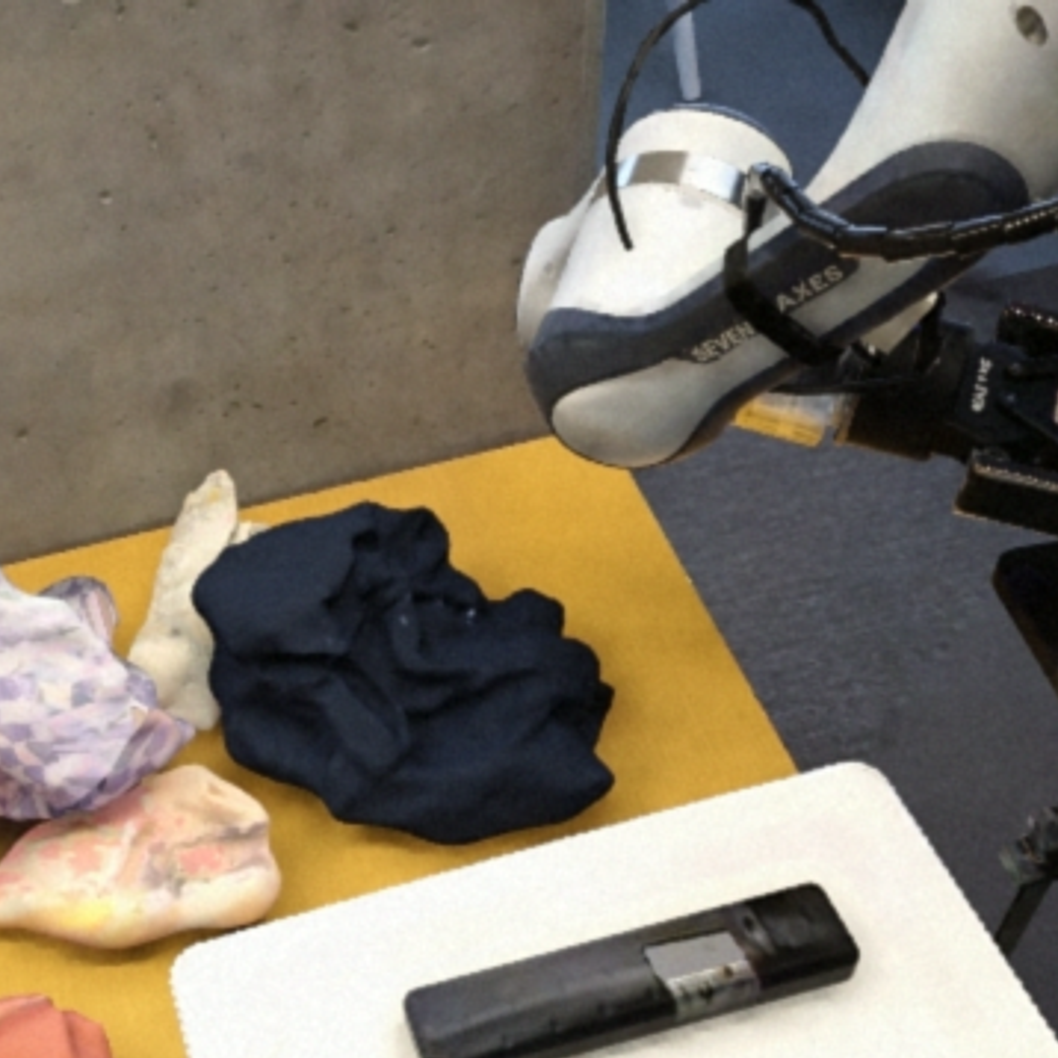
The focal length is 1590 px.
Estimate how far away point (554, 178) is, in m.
1.015
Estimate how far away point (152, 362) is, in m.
1.047
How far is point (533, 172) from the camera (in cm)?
100.8
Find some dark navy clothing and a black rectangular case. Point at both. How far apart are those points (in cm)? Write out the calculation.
Dark navy clothing: at (317, 654), depth ≈ 92.8 cm
Black rectangular case: at (571, 1003), depth ≈ 68.9 cm
Offset across the image ≈ 19.3 cm
Depth offset = 92.8 − 68.9 = 23.9 cm
Total distance = √(offset across the image² + depth offset²) = √(19.3² + 23.9²) = 30.7 cm
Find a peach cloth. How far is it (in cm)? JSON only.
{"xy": [96, 870], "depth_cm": 91.0}
